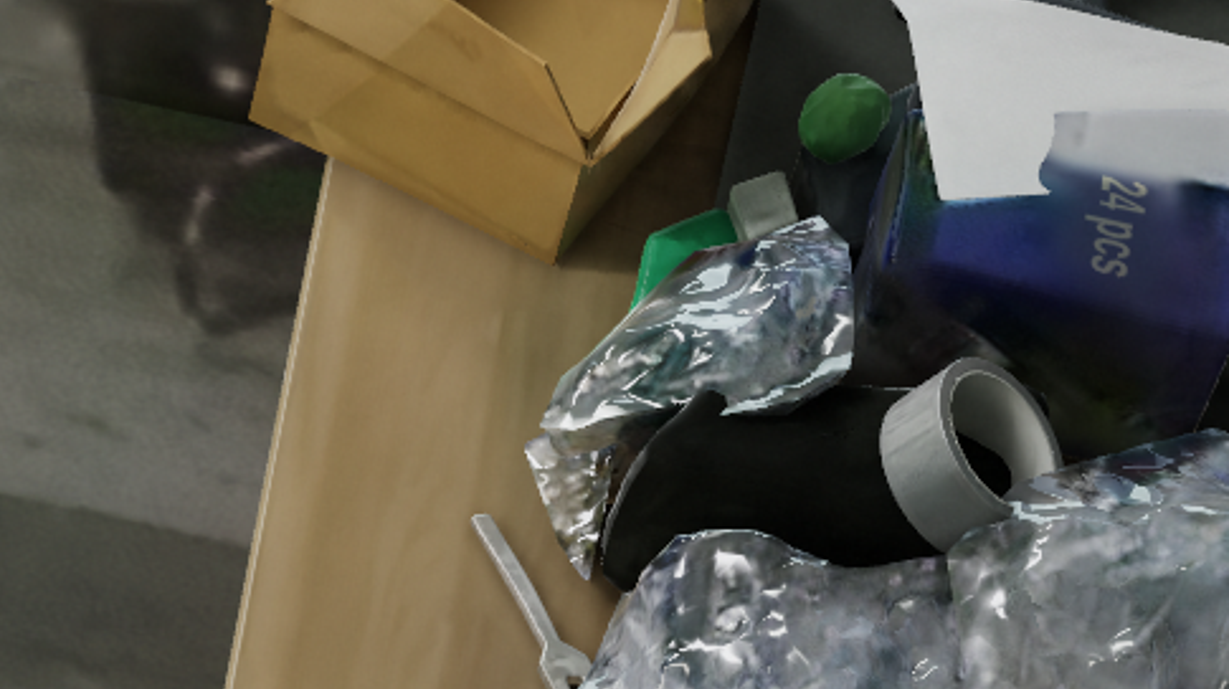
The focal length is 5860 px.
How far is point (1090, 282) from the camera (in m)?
3.225
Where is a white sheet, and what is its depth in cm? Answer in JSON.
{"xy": [1004, 135], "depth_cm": 329.5}
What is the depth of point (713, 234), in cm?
334.6
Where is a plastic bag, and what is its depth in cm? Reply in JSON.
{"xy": [796, 353], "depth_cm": 317.2}
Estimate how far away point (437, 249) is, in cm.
336.1
